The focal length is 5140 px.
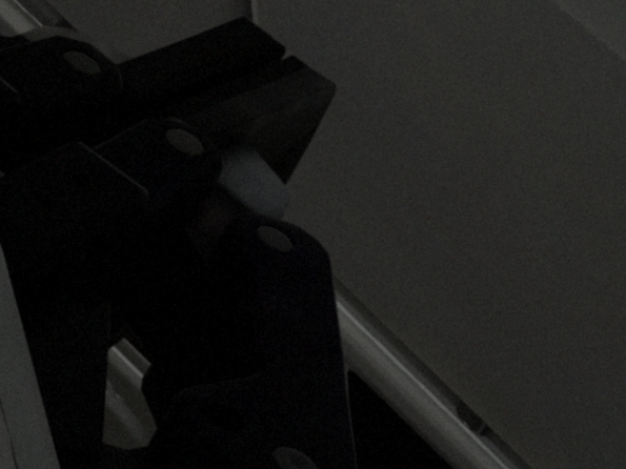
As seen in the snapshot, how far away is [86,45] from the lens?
64.0 centimetres

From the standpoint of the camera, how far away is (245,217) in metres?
0.62

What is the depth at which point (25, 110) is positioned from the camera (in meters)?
0.62

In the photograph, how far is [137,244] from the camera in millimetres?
630

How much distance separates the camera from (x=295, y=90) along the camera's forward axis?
0.66 m

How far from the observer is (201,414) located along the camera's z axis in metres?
0.58

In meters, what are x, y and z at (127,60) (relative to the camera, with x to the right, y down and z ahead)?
(-0.023, -0.022, 0.648)

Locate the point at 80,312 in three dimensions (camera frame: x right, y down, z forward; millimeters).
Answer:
(-27, 9, 594)

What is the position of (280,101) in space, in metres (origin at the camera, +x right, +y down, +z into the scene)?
(-0.004, -0.017, 0.657)

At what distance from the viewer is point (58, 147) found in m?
0.61

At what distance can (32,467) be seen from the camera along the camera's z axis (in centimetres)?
46.9

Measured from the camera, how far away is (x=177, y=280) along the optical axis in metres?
0.63
